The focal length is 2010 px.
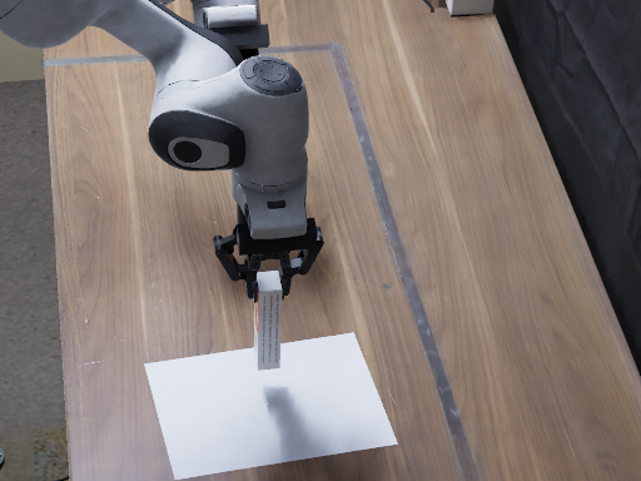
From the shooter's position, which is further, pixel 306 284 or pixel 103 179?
pixel 103 179

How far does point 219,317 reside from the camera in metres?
2.67

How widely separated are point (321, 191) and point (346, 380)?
1.354ft

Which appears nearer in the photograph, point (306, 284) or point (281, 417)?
point (281, 417)

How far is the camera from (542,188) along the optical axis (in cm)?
291.5

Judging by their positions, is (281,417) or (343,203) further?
(343,203)

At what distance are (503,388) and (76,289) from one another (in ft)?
1.95

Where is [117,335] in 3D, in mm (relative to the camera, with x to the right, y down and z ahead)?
(-267, 124, 2644)

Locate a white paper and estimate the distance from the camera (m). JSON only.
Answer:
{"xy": [306, 417], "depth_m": 2.519}

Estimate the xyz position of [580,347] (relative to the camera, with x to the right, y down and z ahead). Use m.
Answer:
(0.340, 0.140, 2.635)

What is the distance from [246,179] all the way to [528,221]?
0.68 metres

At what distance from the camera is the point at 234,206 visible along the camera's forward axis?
287.3cm

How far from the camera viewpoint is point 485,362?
2.61 m

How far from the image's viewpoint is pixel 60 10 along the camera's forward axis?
213.4cm

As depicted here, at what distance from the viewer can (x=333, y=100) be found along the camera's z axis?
309.0 centimetres

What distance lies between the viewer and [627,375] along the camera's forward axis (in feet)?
8.51

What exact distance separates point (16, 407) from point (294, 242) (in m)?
1.64

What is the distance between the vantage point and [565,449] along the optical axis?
97.73 inches
